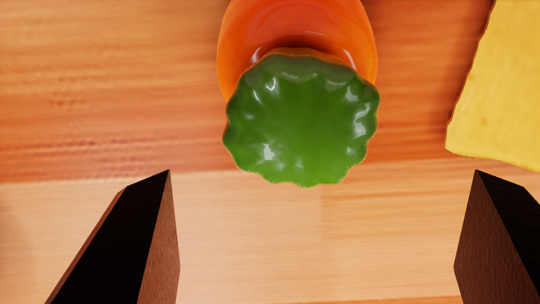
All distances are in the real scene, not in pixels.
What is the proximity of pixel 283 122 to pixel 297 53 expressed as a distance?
1.4 centimetres

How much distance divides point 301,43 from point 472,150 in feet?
0.24

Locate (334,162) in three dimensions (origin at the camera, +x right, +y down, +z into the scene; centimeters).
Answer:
(1.3, 0.2, 13.6)

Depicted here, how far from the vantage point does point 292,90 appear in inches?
4.95

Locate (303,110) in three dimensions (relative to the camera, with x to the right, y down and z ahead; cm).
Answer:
(0.7, -0.8, 12.8)

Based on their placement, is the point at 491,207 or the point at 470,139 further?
the point at 470,139

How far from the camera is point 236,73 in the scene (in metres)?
0.14

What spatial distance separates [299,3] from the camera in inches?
5.53

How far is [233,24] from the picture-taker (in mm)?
146

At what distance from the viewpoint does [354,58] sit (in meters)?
0.14

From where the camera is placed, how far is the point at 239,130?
0.13 metres

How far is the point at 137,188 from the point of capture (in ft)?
0.37

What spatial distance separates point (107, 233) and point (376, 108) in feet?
0.19

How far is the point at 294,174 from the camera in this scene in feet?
0.45

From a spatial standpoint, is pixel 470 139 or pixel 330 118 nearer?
pixel 330 118

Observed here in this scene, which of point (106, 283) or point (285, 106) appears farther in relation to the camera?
point (285, 106)

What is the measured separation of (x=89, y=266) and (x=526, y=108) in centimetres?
13.1
